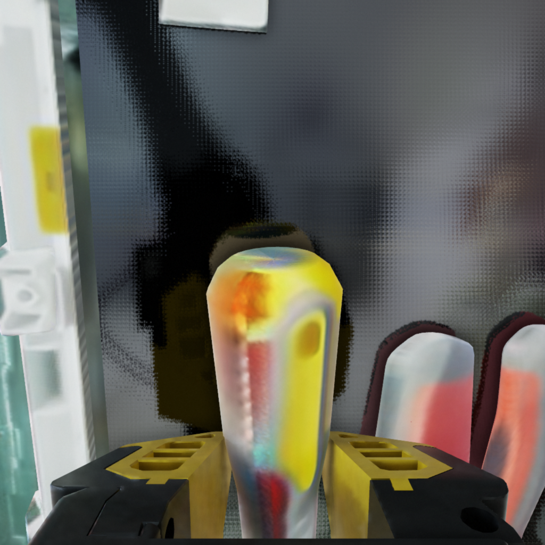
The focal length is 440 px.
In this photo, of point (281, 286) and point (382, 311), the more distant one is point (382, 311).
From the viewpoint of this photo, point (235, 88) is 11.9 cm away.
From the lens, point (38, 395) is about 14.0 cm away.
The camera sees point (490, 201) at a depth of 13.7 cm.
The distance from the camera to point (245, 449) is 12.1 cm.
In this image, the depth of point (227, 364) is roughly 11.3 cm.
